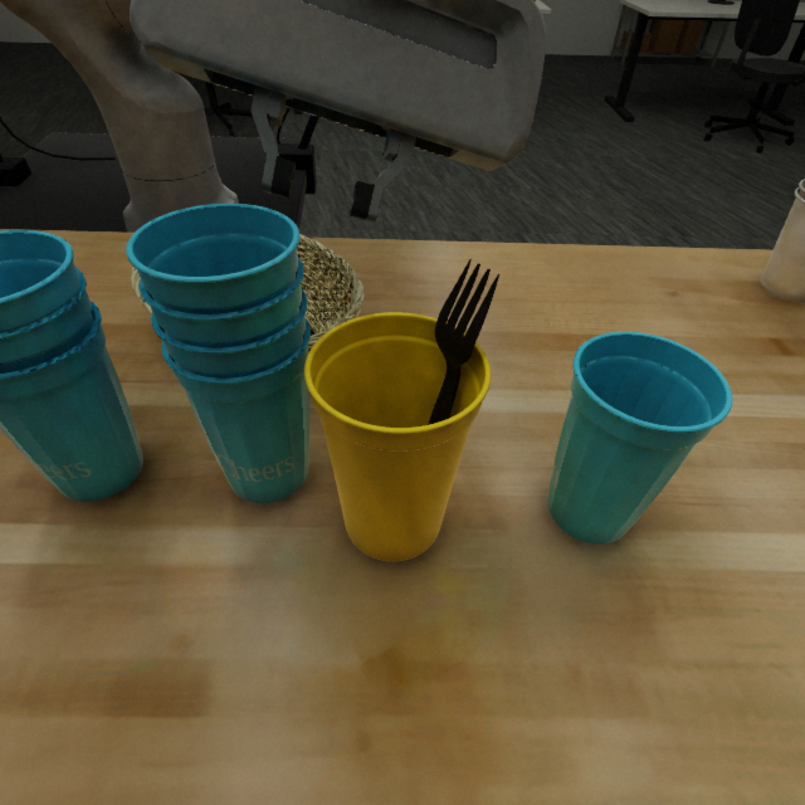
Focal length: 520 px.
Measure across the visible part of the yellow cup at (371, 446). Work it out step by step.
Physical span ~ 12.8 cm
Opposite edges: (344, 525), (418, 314)
Span in pixels = sqrt((418 - 344)**2 + (525 - 314)**2) = 224 px
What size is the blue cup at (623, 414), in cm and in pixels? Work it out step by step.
Physical span ~ 12.3 cm
Opposite edges: (547, 504), (684, 345)
Span in pixels = sqrt((684 - 547)**2 + (504 - 345)**2) = 210 px
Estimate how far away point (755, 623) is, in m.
0.290
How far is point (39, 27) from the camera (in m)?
0.523
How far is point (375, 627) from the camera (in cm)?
28.2
